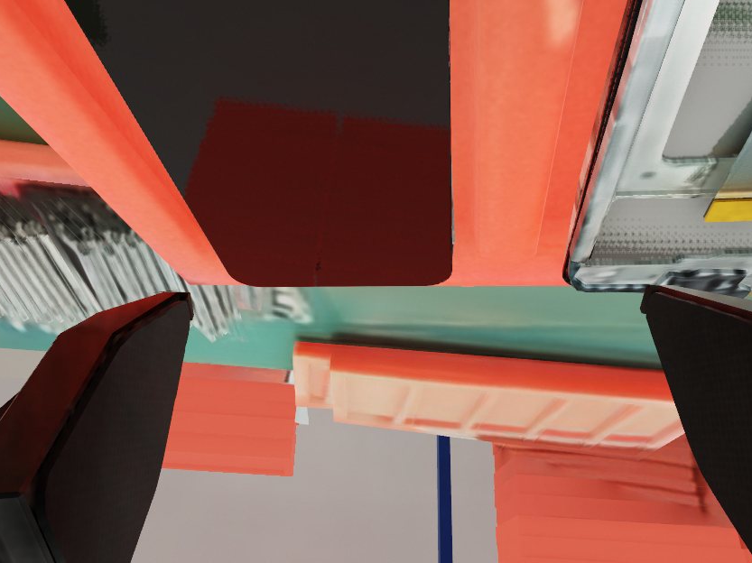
To point right at the point at <515, 156>, the image-frame shift for the gripper is up.
Relative to where the gripper currently aims, the point at <623, 100> lies 4.1 cm to the right and 2.9 cm up.
The camera is separated from the point at <515, 156> by 14.6 cm.
Horizontally, the point at <515, 156> is offset from the gripper to the right.
Along the tool axis, the point at <623, 100> sits beyond the tool tip by 2.9 cm.
